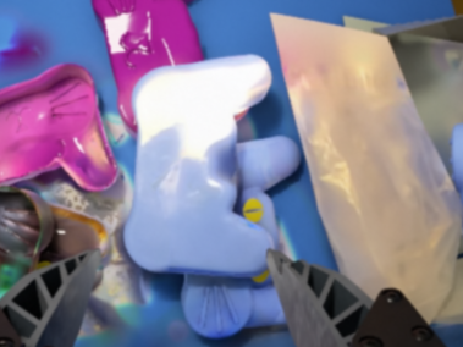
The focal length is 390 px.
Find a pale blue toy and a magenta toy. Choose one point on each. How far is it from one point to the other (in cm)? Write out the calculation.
Pale blue toy: at (172, 219), depth ≈ 19.9 cm
Magenta toy: at (64, 102), depth ≈ 25.4 cm
Offset in the image plane ≈ 9.8 cm
Depth offset = 25.4 − 19.9 = 5.5 cm
Total distance = √(offset in the image plane² + depth offset²) = √(9.8² + 5.5²) = 11.2 cm
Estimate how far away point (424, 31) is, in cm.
25.0
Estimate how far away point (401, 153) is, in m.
0.172
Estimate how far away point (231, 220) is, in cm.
19.8
